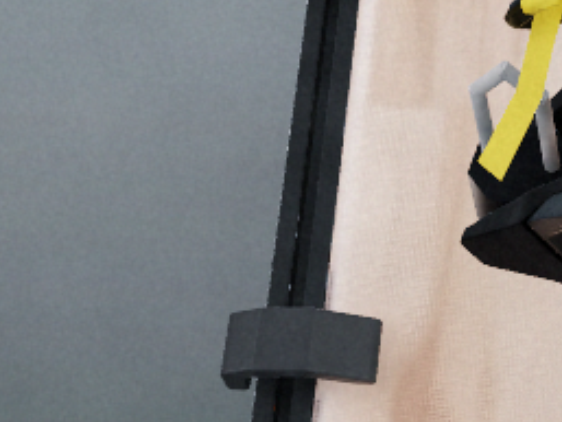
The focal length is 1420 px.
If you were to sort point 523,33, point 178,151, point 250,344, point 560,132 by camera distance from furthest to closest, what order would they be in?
point 178,151
point 523,33
point 250,344
point 560,132

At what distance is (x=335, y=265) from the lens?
48.7 cm

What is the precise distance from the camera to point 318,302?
48.2 centimetres

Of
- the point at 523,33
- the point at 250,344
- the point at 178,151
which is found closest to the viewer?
the point at 250,344

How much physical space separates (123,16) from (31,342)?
39.8cm

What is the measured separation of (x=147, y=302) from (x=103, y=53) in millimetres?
315

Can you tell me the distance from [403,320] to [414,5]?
13.0 centimetres

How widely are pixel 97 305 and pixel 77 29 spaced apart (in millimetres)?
345

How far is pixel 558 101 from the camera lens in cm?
35.6

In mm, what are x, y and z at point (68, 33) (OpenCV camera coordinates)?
(-234, -197, 1620)

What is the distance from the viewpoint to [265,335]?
46.9cm

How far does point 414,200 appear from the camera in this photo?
1.623ft

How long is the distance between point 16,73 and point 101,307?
314mm

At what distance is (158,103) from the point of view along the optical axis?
1556mm

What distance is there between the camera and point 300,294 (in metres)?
0.491

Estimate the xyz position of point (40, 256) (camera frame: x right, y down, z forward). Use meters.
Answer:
(-0.245, 0.047, 1.487)

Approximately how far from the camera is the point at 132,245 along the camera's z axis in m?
1.476

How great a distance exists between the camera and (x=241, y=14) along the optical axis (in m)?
1.596

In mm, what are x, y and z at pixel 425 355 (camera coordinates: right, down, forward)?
(48, 48, 466)

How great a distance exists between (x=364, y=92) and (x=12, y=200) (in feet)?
3.455

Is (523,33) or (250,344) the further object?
(523,33)

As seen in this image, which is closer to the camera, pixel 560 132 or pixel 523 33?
pixel 560 132
